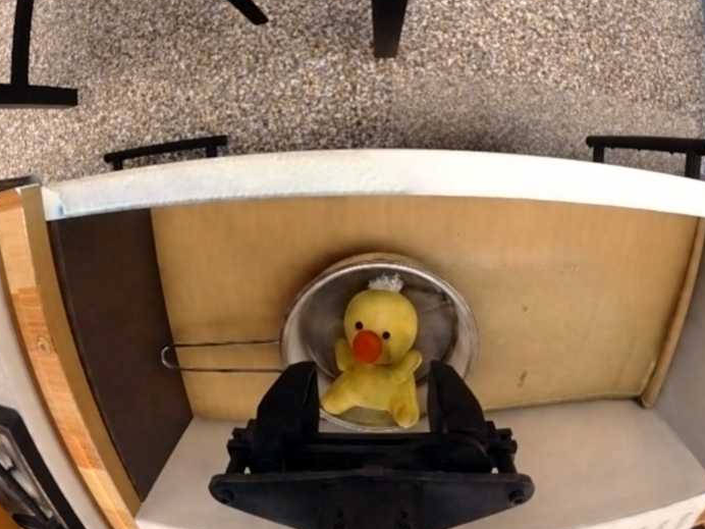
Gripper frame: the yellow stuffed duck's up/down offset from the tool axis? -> Measured in the wrist cam image, the yellow stuffed duck's vertical distance from the end effector's aim line is 1.8 centimetres up.
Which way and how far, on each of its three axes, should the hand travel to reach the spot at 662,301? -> For the tool tip to get to the spot at 662,301, move it 18.5 centimetres to the right, 1.6 centimetres up and 5.3 centimetres forward.
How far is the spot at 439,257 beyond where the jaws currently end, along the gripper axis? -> The along-axis distance from the fingertips to the spot at 439,257 works out to 5.3 centimetres.
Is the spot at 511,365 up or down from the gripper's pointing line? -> In the tool frame, the vertical direction toward the spot at 511,365 is down.
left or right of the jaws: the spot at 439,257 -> Compared with the jaws, the spot at 439,257 is off to the right.
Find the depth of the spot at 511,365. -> The distance from the camera to the spot at 511,365 is 22.9 centimetres.
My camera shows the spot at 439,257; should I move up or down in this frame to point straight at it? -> For the jaws to point directly at the spot at 439,257, the camera frame direction is up.
